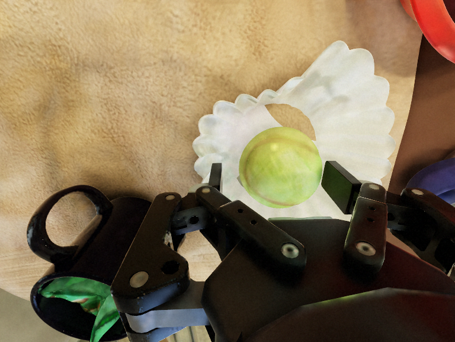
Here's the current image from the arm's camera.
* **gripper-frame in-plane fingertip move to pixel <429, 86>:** right 13.5 centimetres, up 5.7 centimetres
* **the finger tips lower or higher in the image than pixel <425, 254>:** higher
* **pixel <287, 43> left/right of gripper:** right
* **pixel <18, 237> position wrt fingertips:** left 28.0 centimetres, down 10.9 centimetres, forward 4.2 centimetres
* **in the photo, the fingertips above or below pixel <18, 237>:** above
